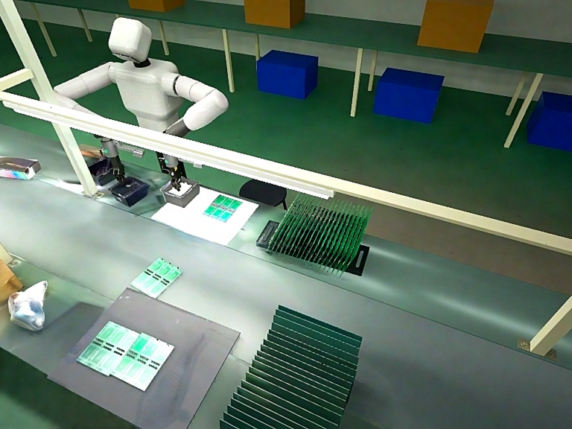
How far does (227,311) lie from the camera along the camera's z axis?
1.36 m

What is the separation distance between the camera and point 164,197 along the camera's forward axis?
1781mm

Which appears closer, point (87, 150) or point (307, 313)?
point (307, 313)

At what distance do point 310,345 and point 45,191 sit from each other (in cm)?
161.5

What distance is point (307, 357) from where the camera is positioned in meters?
1.03

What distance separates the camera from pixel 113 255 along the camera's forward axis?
1.56 metres

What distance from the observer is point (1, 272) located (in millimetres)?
1344

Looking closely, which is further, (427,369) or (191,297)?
(191,297)

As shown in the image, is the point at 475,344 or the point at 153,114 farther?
the point at 153,114

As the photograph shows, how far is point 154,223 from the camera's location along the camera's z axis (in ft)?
5.58

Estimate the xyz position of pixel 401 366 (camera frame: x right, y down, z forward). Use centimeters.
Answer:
(37.7, 49.6, 119.9)

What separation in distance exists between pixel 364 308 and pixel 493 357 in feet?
1.44

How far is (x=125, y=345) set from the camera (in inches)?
48.97

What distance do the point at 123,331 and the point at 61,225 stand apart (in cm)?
72.5

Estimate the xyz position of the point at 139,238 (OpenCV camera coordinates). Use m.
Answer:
(-0.652, 0.108, 1.633)

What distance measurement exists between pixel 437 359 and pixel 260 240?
80.5cm

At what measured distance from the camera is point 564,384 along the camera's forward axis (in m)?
1.15
